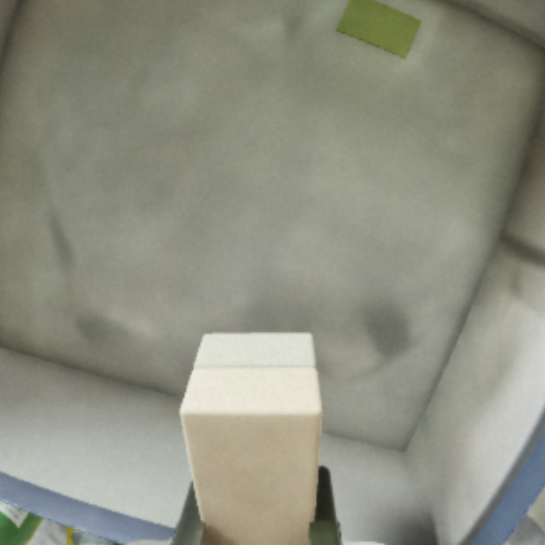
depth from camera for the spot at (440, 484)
Approximately 195 millimeters

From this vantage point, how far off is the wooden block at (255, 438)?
Approximately 73 millimeters

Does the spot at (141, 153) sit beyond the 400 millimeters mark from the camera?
No

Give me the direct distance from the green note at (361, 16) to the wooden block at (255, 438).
Approximately 213 millimeters

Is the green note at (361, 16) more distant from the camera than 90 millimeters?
Yes

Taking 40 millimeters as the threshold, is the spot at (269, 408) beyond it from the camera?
Yes

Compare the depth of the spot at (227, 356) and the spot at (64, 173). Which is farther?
The spot at (64, 173)

